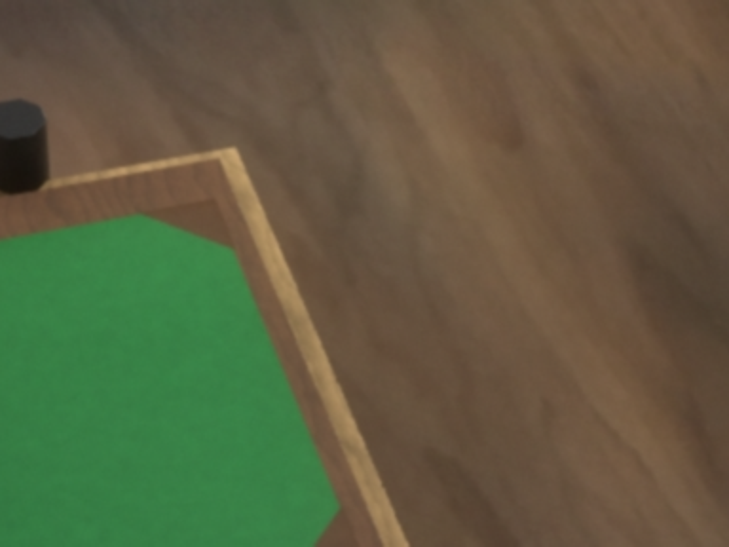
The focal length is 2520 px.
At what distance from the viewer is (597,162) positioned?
99.3 centimetres

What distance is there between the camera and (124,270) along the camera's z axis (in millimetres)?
826

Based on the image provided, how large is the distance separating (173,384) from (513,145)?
0.256 m

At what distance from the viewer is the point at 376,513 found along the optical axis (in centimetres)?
76.2

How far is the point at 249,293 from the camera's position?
0.820m

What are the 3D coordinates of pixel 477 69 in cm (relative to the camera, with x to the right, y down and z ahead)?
(4.6, -8.4, 103.3)

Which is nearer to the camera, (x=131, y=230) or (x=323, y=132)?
(x=131, y=230)

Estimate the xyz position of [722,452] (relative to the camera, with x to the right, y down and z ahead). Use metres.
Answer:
(0.125, 0.063, 0.882)

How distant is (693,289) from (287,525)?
0.826 feet

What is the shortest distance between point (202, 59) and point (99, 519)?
325mm

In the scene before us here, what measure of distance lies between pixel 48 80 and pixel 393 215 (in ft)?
0.518

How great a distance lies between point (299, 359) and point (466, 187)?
20.0 cm

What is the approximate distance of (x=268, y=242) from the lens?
0.848 m

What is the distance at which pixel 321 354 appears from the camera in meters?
0.810

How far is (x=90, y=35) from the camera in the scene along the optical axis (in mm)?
1039

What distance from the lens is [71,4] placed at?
41.49 inches

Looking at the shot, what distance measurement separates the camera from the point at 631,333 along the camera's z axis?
0.924 m

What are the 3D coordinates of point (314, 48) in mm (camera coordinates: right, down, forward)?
(-21, -93, 1039)

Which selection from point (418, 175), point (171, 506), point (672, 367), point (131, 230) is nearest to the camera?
point (171, 506)

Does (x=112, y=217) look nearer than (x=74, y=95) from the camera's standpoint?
Yes

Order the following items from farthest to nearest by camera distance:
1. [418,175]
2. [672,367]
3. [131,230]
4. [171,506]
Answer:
[418,175] > [672,367] > [131,230] > [171,506]

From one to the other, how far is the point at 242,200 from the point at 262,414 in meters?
0.107

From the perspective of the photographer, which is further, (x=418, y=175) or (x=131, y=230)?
(x=418, y=175)
